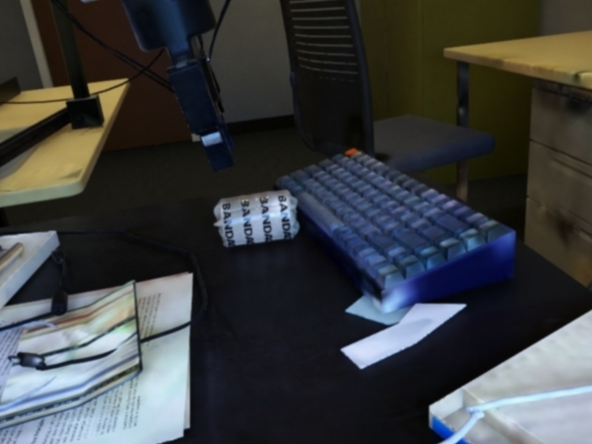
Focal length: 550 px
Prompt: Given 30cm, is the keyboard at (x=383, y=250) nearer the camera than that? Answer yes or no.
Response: no

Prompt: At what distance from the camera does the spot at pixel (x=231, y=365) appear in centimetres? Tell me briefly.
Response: 39.9cm or so.

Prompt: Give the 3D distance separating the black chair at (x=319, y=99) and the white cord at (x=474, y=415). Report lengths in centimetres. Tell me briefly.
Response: Best guess: 153.5cm.

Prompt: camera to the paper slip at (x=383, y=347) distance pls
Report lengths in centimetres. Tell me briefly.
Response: Close to 39.5cm.

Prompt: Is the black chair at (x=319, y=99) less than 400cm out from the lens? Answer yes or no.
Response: yes

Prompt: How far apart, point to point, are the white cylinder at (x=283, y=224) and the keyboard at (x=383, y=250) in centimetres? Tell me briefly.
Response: Just about 13.4cm.

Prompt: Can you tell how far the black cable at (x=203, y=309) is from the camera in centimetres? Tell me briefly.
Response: Around 45.6cm.

